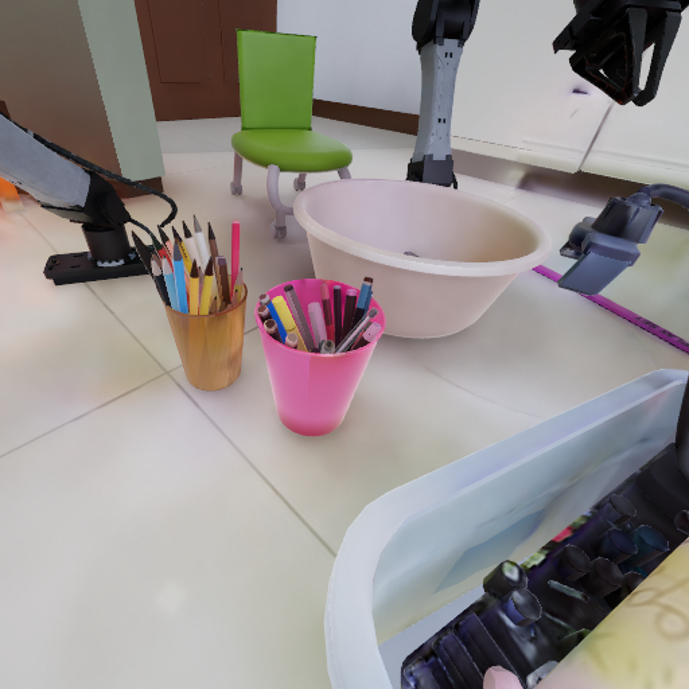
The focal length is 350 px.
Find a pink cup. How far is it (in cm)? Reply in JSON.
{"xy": [294, 377], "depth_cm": 29.4}
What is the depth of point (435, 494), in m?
0.138
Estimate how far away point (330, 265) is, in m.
0.471
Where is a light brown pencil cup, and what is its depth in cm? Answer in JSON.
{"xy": [197, 335], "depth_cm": 34.0}
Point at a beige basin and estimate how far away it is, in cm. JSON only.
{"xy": [473, 264], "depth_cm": 37.6}
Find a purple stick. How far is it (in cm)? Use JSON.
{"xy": [627, 314], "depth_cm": 57.5}
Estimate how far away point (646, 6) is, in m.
0.330
